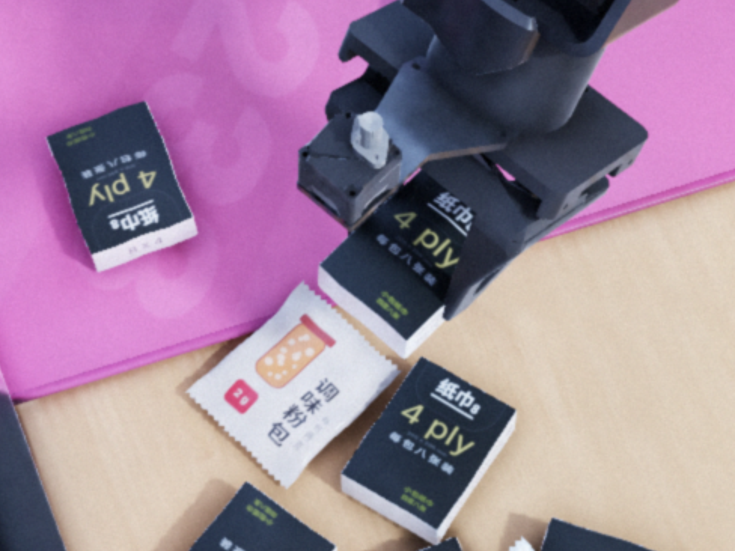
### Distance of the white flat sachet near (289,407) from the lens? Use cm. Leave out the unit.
82.2

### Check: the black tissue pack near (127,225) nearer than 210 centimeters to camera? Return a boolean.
true

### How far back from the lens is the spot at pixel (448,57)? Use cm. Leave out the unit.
67.9

